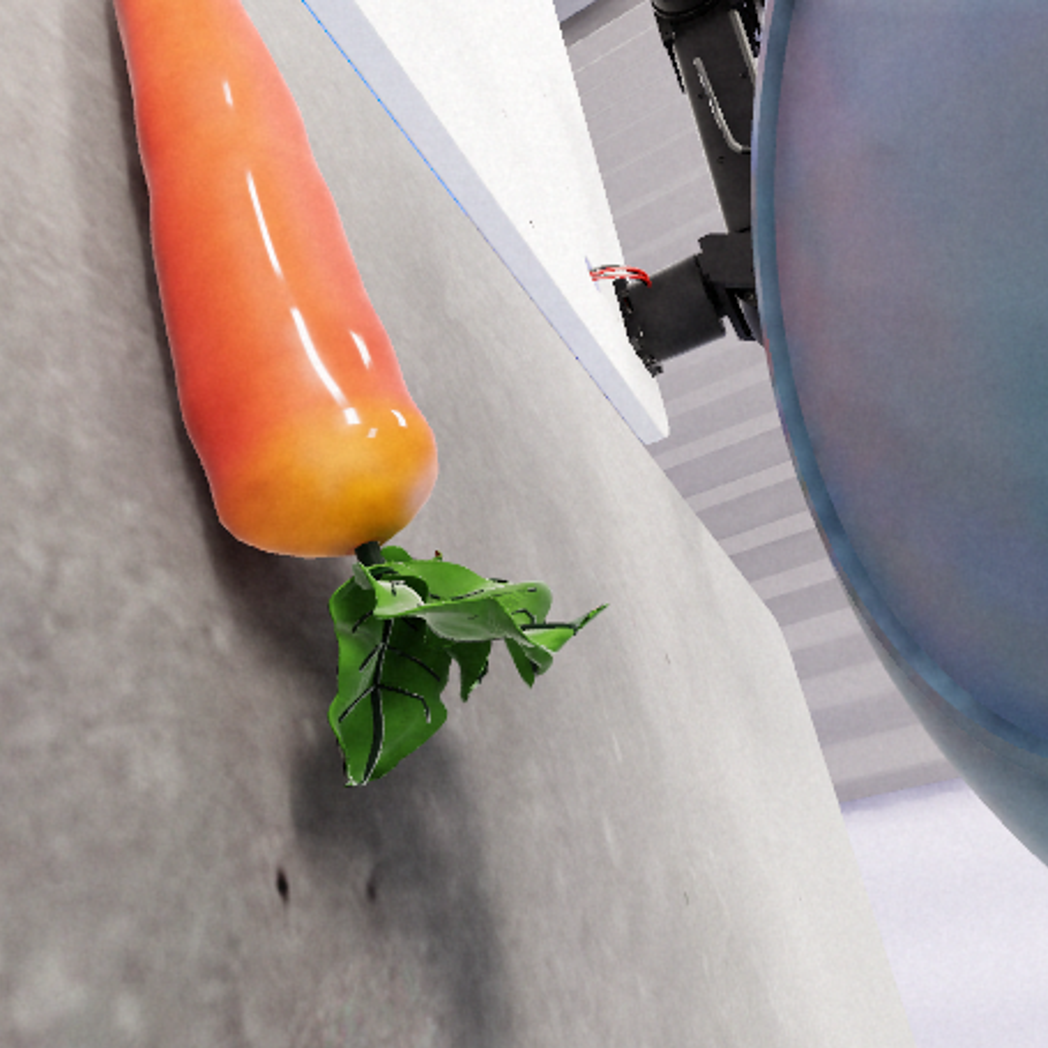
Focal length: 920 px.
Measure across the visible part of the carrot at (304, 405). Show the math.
Physical size ≈ 11.2 cm
Opposite edges: (136, 121), (472, 688)
Apparent size = √((472 − 136)² + (688 − 121)²) = 659 px
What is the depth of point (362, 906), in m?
0.157
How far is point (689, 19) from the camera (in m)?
0.683
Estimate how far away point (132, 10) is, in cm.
16.5
